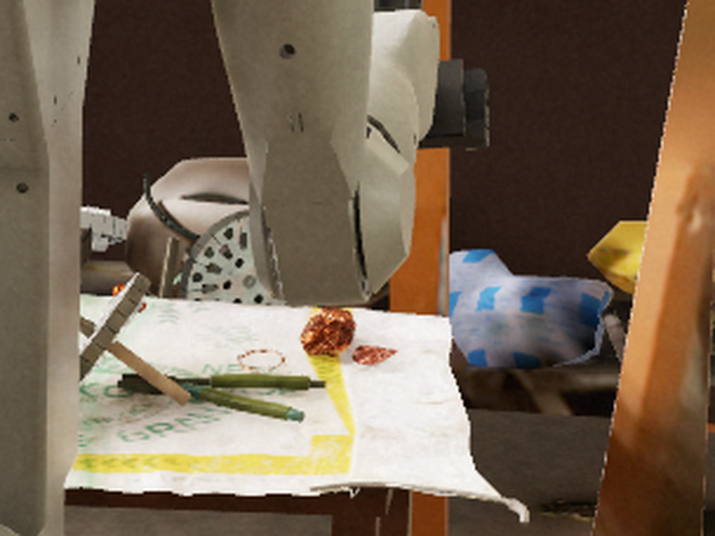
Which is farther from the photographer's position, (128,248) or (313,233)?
(128,248)

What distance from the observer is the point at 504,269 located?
14.285ft

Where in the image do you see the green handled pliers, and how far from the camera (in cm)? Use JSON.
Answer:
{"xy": [264, 382], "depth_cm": 387.5}

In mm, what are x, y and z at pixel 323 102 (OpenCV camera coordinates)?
(-23, -111, 3073)

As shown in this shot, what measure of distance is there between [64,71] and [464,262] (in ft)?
4.128

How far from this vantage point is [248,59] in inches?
120.93

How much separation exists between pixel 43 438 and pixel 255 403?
65.5 centimetres

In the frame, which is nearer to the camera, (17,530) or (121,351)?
(17,530)

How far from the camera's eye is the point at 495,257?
14.374 feet

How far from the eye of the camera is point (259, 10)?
3.054m

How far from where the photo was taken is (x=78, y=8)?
3.202 meters

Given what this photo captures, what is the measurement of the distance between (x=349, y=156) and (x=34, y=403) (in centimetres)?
28.4

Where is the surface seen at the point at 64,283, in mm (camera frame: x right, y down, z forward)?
(-205, 11, 3215)

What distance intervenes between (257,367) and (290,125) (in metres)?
0.859

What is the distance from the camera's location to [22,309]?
3142 mm

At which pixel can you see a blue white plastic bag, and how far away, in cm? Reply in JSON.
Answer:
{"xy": [544, 311], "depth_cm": 429.1}

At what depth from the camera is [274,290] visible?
315.5 centimetres

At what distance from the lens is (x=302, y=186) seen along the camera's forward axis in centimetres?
310.0

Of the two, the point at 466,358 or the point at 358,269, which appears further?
the point at 466,358
